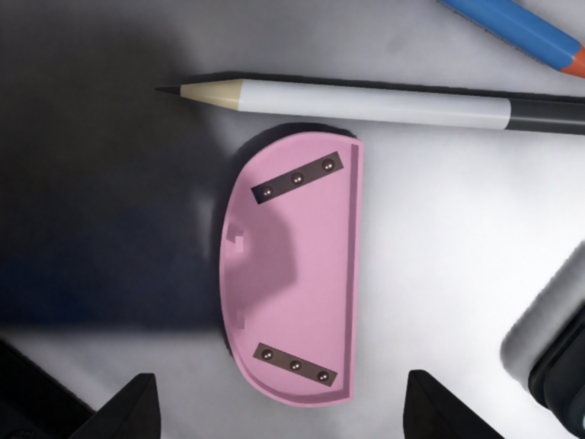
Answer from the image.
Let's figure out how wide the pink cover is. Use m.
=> About 0.034 meters.
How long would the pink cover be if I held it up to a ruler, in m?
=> About 0.071 meters.
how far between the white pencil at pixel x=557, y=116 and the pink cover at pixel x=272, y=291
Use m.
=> About 0.079 meters.
